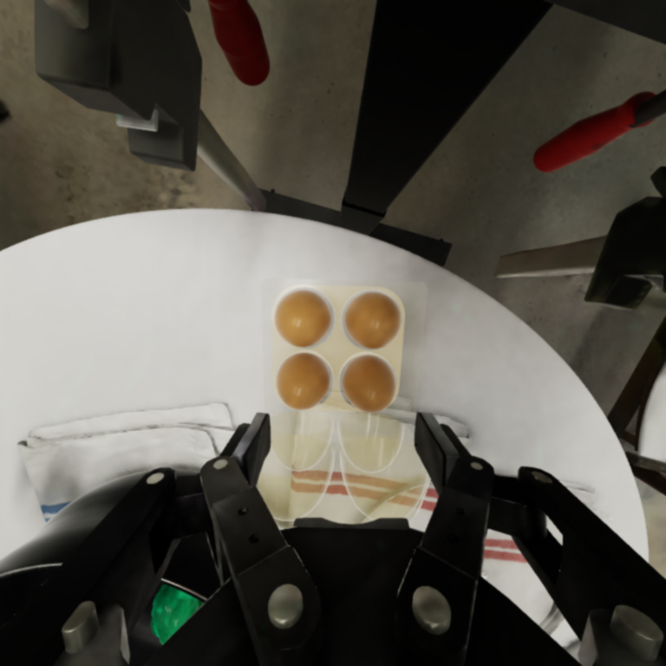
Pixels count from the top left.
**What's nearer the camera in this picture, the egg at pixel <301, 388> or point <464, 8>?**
point <464, 8>

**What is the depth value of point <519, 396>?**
approx. 25.7 centimeters

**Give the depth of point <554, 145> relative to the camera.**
approx. 17.5 centimeters

